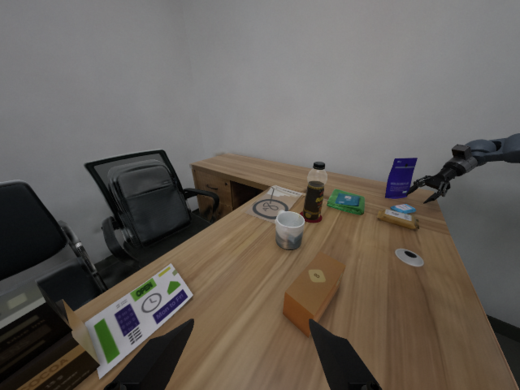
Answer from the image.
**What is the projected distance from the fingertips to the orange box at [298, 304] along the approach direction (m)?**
0.207 m

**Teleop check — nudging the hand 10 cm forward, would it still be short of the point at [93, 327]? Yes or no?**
yes

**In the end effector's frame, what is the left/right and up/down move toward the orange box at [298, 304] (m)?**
0.080 m right, 0.086 m down

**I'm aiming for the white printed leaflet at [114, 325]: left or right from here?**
left

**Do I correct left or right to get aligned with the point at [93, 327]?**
left

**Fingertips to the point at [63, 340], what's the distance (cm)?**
33.6 cm

